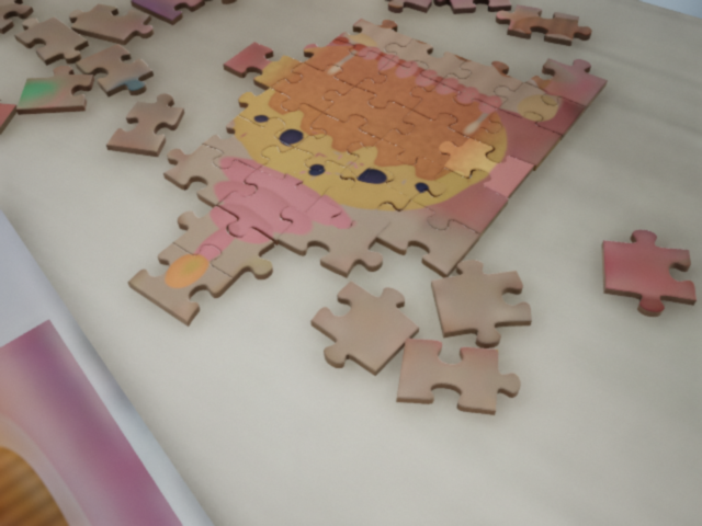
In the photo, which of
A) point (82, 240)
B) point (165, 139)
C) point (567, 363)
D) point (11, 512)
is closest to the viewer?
point (11, 512)

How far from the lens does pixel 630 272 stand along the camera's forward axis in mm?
172

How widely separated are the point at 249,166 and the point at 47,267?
0.06 meters

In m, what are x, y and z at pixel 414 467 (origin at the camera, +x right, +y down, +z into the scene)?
(0.013, 0.041, 0.145)

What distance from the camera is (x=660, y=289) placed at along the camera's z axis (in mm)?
168

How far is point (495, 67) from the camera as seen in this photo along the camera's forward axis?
22.3cm

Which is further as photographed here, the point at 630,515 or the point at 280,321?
the point at 280,321

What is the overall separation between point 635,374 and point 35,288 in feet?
0.45

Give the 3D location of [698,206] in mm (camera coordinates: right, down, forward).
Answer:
(90, -15, 188)

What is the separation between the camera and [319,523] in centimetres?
13.8

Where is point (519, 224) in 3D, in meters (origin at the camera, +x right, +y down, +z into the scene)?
(0.043, -0.010, 0.186)

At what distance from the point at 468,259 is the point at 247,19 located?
0.411 feet

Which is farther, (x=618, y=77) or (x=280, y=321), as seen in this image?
(x=618, y=77)

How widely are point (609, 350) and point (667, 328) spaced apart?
16 mm

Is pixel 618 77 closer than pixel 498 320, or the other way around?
pixel 498 320

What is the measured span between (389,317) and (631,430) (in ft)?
0.18

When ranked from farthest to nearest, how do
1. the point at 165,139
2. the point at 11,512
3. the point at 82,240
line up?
1. the point at 165,139
2. the point at 82,240
3. the point at 11,512

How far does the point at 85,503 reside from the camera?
0.453 feet

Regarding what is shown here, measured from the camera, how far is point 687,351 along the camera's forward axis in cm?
16.1

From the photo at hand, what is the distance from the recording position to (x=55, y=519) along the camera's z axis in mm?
136

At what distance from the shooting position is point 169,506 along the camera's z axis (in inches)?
5.37

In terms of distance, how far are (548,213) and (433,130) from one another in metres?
0.04

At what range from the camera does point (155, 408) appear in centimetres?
15.4
